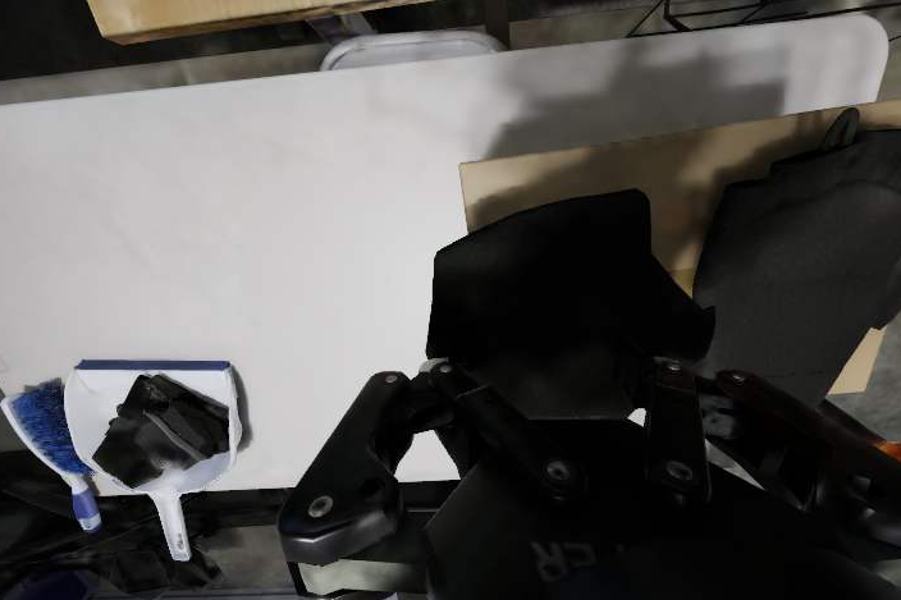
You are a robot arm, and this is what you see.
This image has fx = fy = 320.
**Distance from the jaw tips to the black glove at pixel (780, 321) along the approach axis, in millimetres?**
Close to 27 mm.

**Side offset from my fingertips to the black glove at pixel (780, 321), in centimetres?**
That's 15.4 cm to the right.

